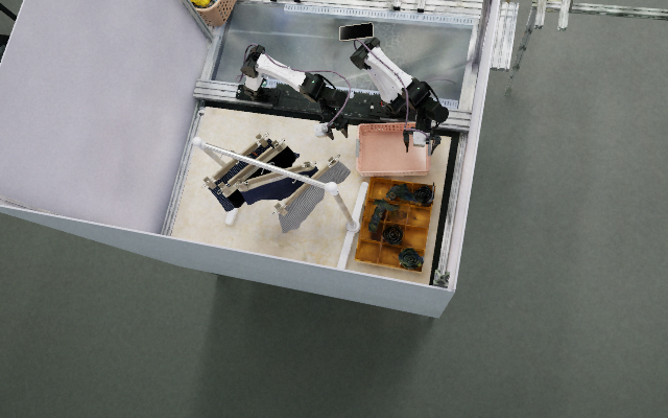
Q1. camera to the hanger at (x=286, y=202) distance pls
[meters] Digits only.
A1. 1.70

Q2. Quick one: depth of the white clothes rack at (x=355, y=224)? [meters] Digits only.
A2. 2.07

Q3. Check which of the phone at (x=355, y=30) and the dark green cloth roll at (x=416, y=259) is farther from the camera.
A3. phone

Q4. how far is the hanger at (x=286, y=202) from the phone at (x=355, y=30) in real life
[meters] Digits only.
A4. 1.06

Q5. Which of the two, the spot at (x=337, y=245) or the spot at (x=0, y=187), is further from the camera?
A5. spot at (x=337, y=245)

